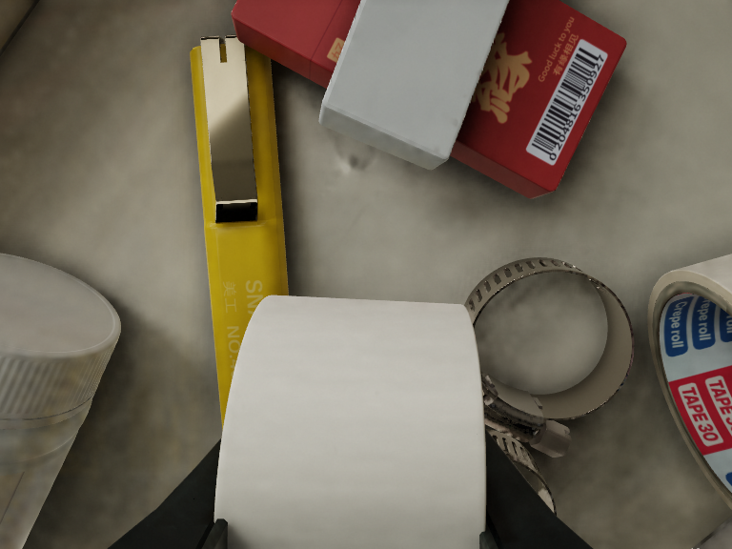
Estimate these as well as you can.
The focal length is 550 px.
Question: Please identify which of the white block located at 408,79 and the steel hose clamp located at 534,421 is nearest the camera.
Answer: white block

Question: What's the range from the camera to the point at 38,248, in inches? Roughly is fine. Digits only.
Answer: 5

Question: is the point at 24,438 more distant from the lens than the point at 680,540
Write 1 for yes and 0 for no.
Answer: 0

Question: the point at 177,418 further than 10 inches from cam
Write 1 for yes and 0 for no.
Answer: 0

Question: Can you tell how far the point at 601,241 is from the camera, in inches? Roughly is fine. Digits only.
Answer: 5

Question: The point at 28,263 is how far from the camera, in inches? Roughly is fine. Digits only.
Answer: 5

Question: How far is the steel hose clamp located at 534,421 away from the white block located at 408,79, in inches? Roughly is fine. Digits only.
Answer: 3

